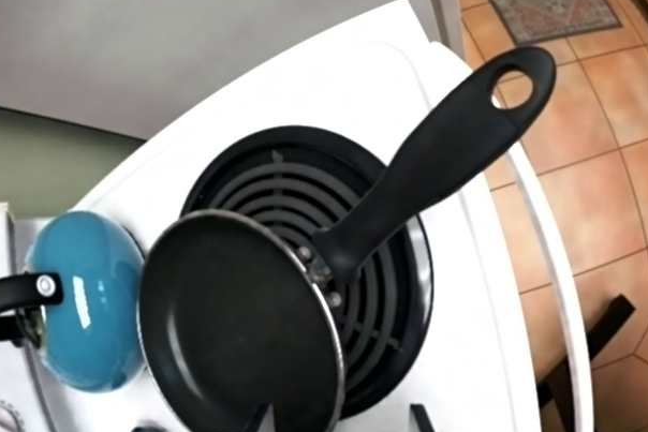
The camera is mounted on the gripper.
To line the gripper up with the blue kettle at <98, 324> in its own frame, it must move 1.3 centimeters up.
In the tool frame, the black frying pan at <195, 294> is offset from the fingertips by 13.2 centimeters to the left, 3.7 centimeters up and 12.4 centimeters forward.
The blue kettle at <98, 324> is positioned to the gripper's left.
